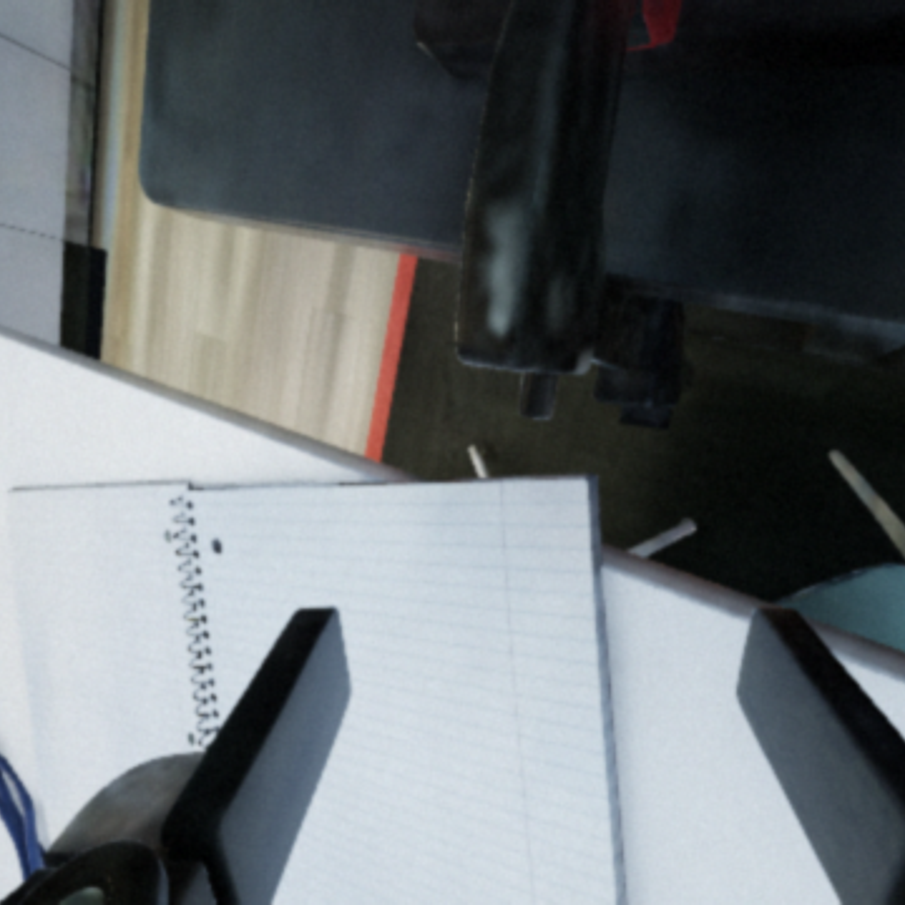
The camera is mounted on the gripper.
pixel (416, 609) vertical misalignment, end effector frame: down 2.0 inches
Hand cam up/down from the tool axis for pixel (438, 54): up
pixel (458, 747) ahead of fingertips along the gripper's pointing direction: 1.7 inches
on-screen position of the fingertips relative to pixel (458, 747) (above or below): above
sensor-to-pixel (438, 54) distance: 4.4 inches
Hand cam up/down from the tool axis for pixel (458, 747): down
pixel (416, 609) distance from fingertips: 3.6 inches
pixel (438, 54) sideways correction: left 0.9 inches
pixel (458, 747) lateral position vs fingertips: left 1.0 inches
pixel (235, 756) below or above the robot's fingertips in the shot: below
